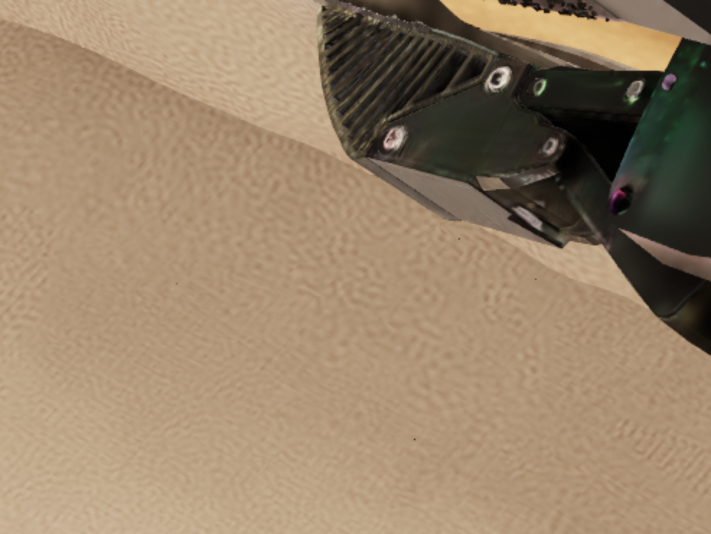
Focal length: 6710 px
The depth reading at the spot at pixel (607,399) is 1.4 m.
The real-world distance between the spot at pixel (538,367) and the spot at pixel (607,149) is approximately 0.2 m.
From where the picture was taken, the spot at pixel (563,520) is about 1.3 m away.
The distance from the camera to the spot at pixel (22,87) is 1.4 m.
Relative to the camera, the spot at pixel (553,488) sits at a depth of 1.4 m.
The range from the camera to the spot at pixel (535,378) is 1.4 m.
